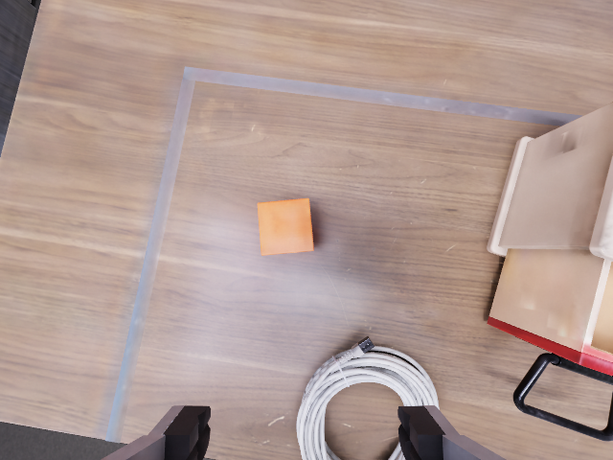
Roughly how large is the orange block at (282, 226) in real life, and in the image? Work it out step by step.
Actual size ~ 5.2 cm
Edges: (259, 229), (311, 224)
Apparent size = sqrt((311 - 259)**2 + (229 - 224)**2) = 52 px
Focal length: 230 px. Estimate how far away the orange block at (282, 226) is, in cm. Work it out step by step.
Depth = focal length * actual size / apparent size = 230 * 5.2 / 52 = 23.0 cm
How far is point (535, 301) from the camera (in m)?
0.216
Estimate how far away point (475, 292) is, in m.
0.273
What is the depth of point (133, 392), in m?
0.269
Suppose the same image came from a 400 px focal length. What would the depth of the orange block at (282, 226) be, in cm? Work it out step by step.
Depth = focal length * actual size / apparent size = 400 * 5.2 / 52 = 40.0 cm
